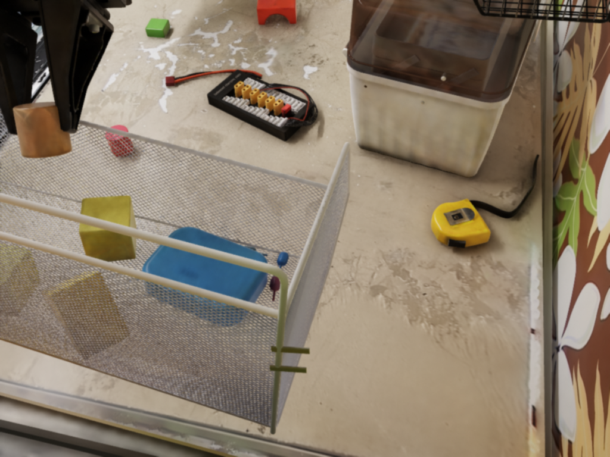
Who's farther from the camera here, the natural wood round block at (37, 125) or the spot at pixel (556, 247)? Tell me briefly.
The spot at pixel (556, 247) is further away.
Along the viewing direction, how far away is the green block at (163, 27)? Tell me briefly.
About 97.5 centimetres from the camera.
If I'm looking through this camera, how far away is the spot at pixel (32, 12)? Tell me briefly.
It's 39.5 centimetres away.
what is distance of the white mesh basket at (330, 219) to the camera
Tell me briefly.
33.4 centimetres, roughly.
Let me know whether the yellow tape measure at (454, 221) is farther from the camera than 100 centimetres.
No.
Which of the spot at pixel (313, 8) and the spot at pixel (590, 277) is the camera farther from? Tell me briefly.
It's the spot at pixel (313, 8).
